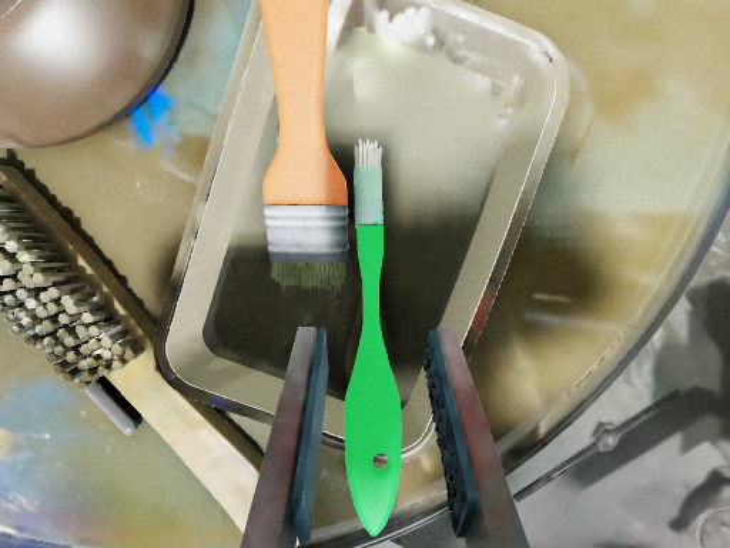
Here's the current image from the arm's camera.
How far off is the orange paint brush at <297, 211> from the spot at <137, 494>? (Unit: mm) 174
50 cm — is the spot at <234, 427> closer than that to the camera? yes
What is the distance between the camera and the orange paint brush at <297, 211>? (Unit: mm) 149
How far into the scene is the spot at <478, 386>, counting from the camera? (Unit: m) 0.184
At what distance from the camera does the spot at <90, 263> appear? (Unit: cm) 16.6
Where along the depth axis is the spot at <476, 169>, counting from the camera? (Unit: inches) 6.2
